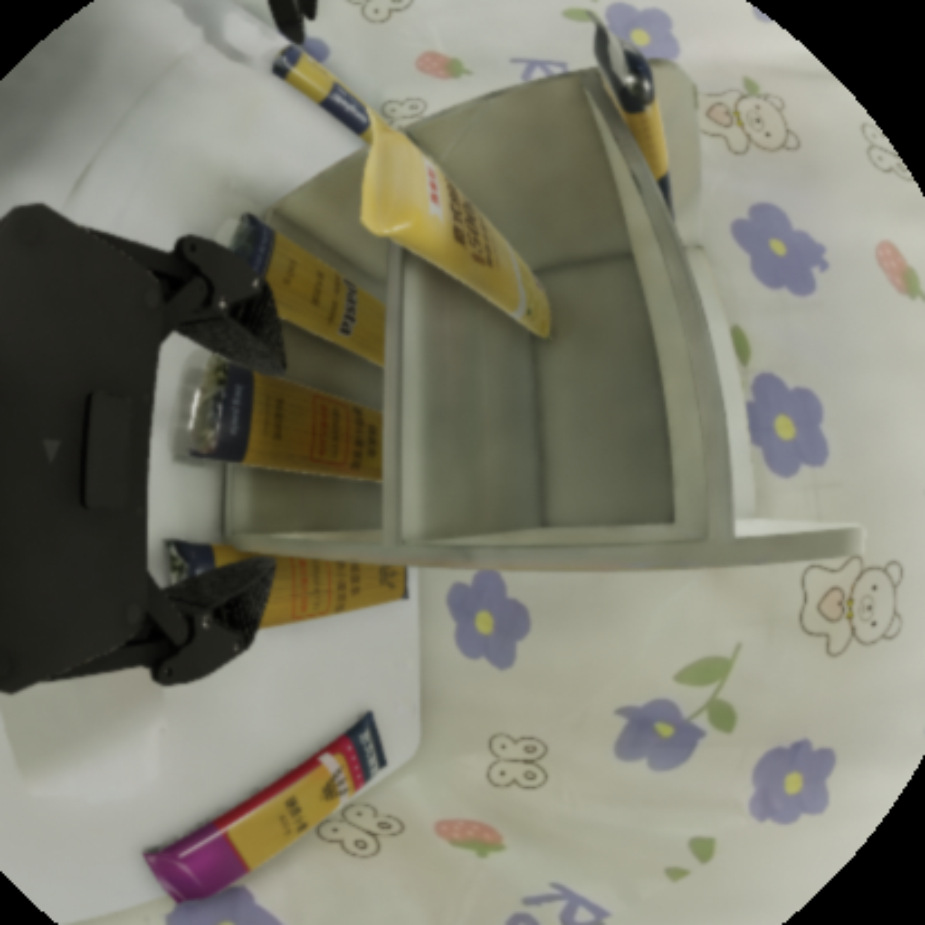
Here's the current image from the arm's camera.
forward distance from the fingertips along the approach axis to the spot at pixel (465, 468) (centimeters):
7.1
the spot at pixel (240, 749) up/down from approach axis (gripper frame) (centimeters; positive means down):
+24.3
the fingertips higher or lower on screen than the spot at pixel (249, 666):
higher
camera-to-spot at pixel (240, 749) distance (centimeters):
26.5
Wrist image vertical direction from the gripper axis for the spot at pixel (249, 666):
down
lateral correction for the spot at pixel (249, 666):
left
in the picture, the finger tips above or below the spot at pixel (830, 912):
above
